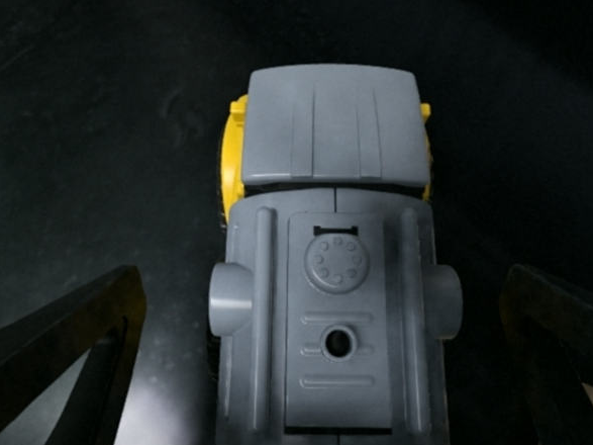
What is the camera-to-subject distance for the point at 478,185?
0.16 meters

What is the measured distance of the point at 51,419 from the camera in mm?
134

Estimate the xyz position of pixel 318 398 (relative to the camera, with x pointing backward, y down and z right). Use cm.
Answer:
(-7.3, 3.0, 0.4)

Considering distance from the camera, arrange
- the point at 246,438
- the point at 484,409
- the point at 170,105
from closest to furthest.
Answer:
the point at 246,438 → the point at 484,409 → the point at 170,105

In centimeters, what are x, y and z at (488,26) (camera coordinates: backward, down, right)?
(-17.5, -7.9, 7.7)

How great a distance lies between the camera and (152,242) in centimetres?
14.9

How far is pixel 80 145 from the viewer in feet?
0.52

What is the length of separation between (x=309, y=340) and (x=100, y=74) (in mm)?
144

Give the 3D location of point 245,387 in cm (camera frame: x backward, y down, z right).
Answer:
(-7.8, 3.0, -0.9)

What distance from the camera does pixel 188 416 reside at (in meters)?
0.13

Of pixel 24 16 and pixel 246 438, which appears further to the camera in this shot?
pixel 24 16

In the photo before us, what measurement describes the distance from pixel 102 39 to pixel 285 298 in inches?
5.82

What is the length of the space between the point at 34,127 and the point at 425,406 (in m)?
0.16

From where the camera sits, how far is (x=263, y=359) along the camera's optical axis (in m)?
0.07

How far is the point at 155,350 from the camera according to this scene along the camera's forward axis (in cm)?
13.9

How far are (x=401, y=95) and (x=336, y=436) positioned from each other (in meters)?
0.07

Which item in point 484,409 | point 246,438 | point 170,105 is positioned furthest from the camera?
point 170,105

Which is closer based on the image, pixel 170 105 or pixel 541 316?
pixel 541 316

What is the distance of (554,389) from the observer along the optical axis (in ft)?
0.29

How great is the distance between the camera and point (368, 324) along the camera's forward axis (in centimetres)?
7.6

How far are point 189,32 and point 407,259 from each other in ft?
0.46

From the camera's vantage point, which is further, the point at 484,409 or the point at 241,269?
the point at 484,409

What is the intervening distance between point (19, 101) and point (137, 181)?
0.06m
